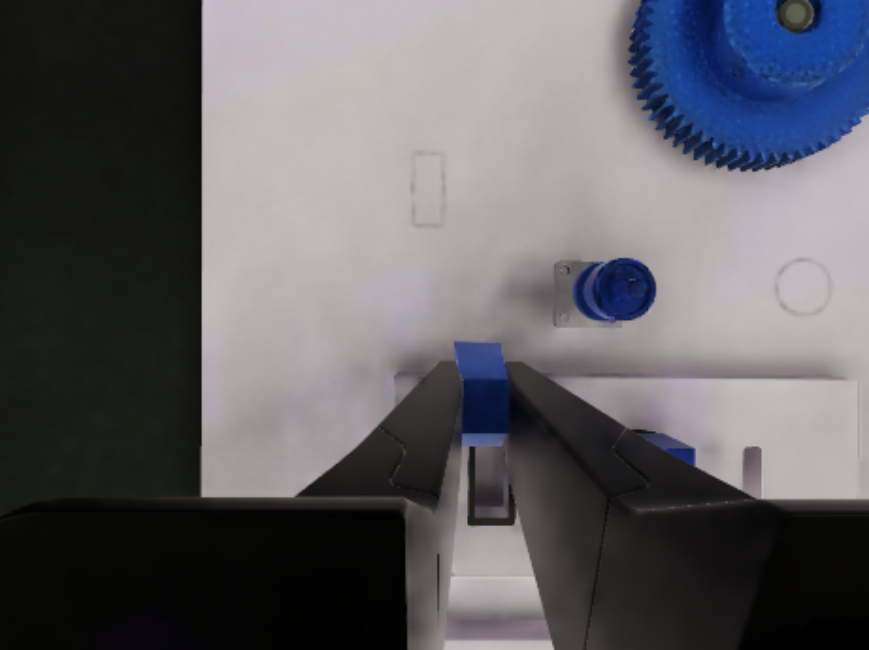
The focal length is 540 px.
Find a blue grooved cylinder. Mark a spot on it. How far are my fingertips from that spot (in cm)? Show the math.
Where the fingertips would meet: pixel (473, 385), depth ≈ 10.9 cm
Blue grooved cylinder: pixel (600, 291), depth ≈ 11.6 cm
Ahead = object depth − fingertip depth = 11.6 − 10.9 = 0.7 cm
Right of the fingertips ≈ 2.8 cm
Down from the fingertips ≈ -2.0 cm
Total distance = √(ahead² + right² + down²) = √(0.7² + 2.8² + (-2.0)²) = 3.5 cm
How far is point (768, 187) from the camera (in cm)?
14.2
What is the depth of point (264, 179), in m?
0.141
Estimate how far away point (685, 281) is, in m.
0.142
